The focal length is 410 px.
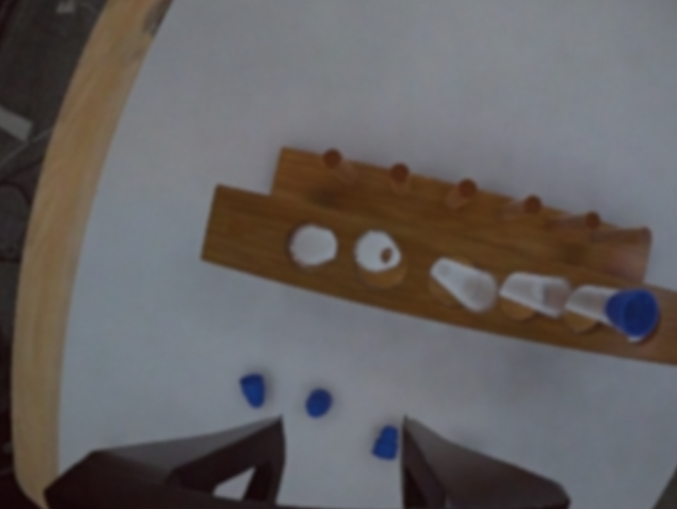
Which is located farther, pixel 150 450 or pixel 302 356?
pixel 302 356

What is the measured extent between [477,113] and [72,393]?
38.4 centimetres

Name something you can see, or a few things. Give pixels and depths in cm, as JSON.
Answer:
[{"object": "clear test tube", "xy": [558, 299], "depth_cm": 13.6}]

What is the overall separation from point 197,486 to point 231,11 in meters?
0.292

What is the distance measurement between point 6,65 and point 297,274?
1605 mm

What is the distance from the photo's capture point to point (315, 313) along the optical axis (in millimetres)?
252

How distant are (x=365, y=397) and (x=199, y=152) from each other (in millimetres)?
193

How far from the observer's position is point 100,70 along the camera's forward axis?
0.298 meters

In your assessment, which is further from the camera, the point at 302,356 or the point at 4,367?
the point at 4,367

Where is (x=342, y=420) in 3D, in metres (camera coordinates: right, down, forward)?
(0.001, 0.108, 0.252)

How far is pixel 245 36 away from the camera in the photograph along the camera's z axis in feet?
0.830

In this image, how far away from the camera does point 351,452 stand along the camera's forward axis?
25.2 cm

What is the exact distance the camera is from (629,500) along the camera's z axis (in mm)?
219

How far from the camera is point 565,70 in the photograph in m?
0.218

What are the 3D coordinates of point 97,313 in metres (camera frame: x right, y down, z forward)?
(-0.189, 0.048, 0.282)

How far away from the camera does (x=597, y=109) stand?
216mm

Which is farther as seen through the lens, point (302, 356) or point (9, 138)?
point (9, 138)

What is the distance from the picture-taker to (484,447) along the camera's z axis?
9.35 inches
